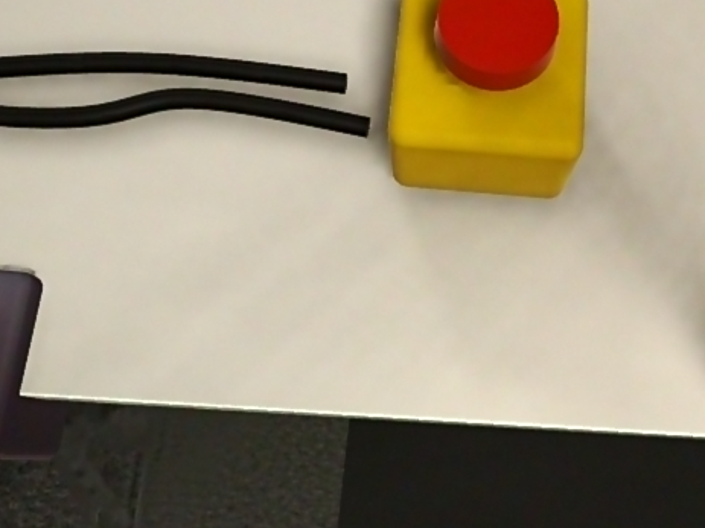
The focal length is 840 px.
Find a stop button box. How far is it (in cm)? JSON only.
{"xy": [465, 110], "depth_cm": 29.5}
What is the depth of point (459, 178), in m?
0.324
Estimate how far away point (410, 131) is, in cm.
29.3
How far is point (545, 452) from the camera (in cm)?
103.7
